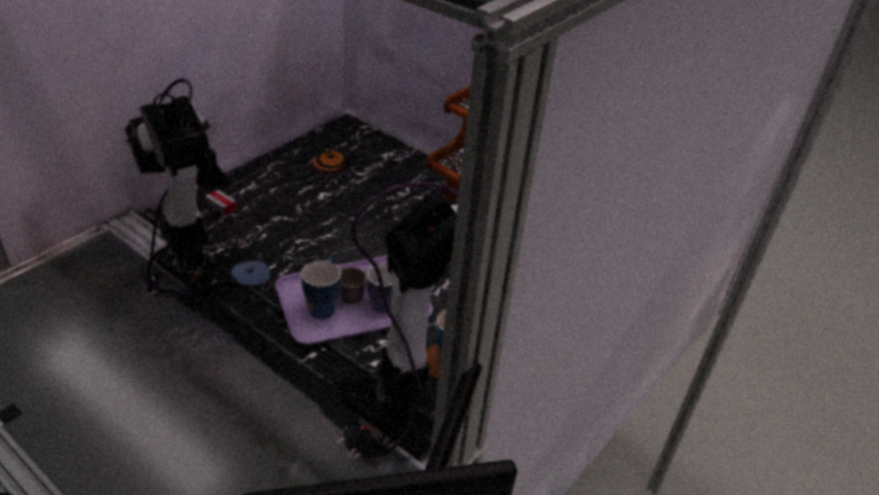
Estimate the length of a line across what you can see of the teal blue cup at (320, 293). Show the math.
Actual span ≈ 12.3 cm
Edge pixels: (320, 261), (320, 319)
Span in pixels = 319 - 261 = 58 px
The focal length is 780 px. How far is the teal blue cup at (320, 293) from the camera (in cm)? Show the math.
Distance from the camera = focal length × actual span / span in pixels = 780 × 12.3 / 58 = 165.4 cm
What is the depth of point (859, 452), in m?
2.365
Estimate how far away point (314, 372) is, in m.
1.544
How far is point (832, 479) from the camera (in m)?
2.290
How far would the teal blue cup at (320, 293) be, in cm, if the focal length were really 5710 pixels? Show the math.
Distance from the camera = focal length × actual span / span in pixels = 5710 × 12.3 / 58 = 1210.9 cm
